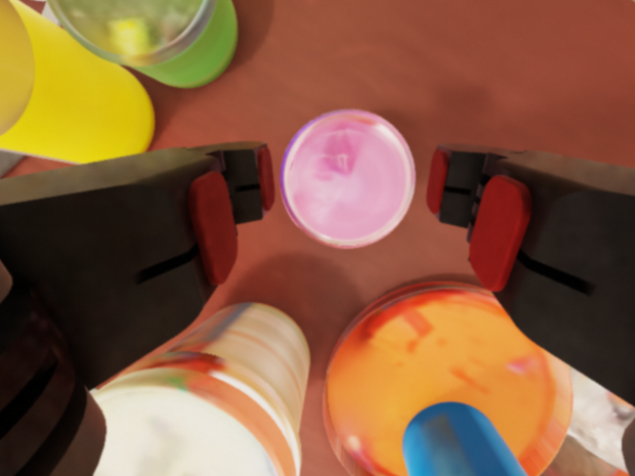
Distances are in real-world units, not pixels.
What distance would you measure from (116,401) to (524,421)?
349 millimetres

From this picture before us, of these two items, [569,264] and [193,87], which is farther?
[193,87]

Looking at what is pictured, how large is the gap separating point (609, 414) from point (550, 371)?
57.4 centimetres

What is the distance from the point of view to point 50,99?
6.69 inches

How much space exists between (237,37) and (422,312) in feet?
1.008

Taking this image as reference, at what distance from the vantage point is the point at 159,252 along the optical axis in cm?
6.3

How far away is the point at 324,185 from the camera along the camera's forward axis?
0.629 feet

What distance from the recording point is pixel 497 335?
229mm

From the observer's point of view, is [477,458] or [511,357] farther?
[511,357]

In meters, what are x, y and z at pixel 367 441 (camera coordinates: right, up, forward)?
(0.057, -0.216, 0.259)

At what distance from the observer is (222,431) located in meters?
0.136

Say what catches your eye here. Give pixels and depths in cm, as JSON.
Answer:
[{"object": "green lidded paint jar", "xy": [211, 47], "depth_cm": 20.2}, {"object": "pink paint jar", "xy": [348, 173], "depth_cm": 18.8}]

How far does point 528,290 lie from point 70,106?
266 millimetres

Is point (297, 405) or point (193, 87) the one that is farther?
point (193, 87)

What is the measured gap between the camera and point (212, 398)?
13.0cm

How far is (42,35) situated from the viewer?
0.540 feet

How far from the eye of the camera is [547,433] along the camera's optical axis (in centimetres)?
23.1

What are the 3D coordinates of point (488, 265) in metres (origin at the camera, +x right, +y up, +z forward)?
(0.055, -0.009, 0.074)
